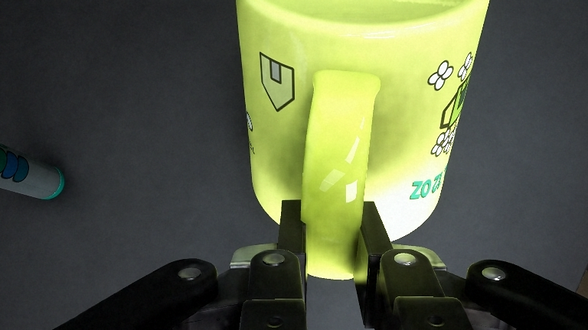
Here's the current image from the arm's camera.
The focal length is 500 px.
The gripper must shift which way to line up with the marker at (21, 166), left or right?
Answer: left
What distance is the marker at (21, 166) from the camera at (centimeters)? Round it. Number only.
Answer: 21
